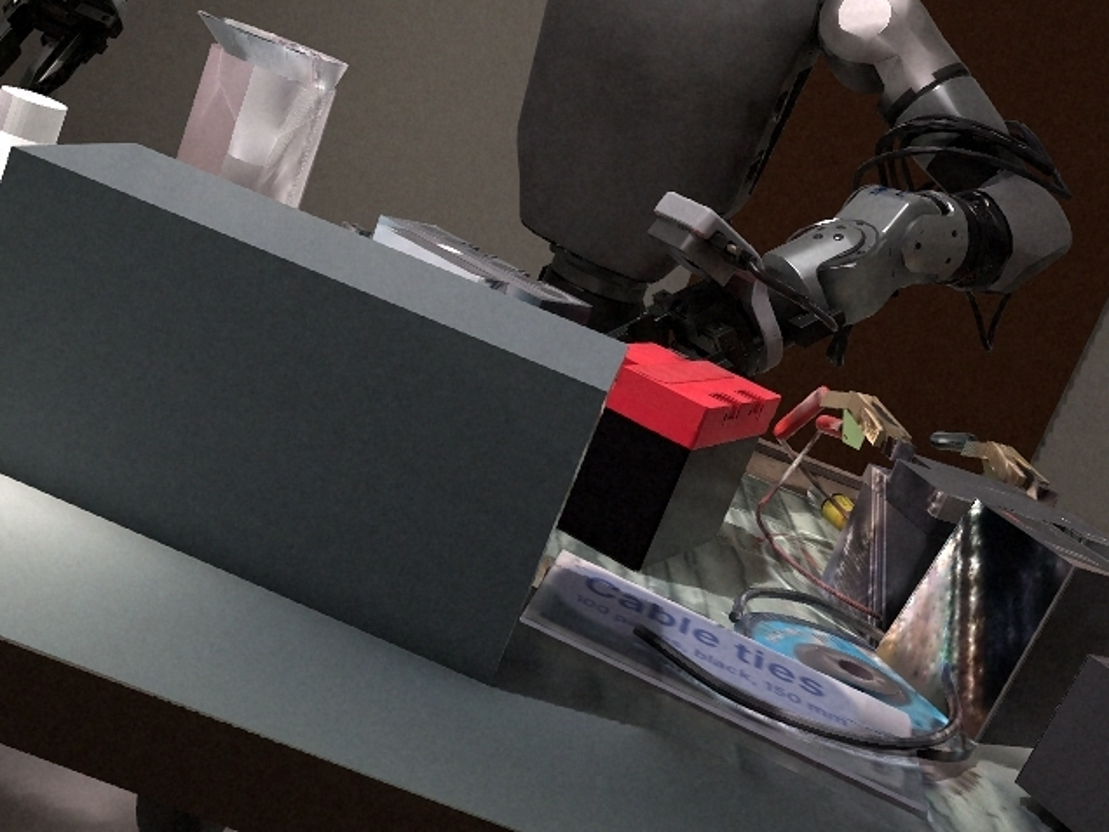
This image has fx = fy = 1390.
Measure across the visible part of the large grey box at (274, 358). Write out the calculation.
Real span ≈ 13.7 cm
Endpoints: (193, 557), (330, 223)
Span in pixels = √((330 − 193)² + (557 − 223)²) = 361 px
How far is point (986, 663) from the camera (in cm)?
58.5
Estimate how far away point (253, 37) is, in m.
0.84
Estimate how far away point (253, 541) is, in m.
0.48
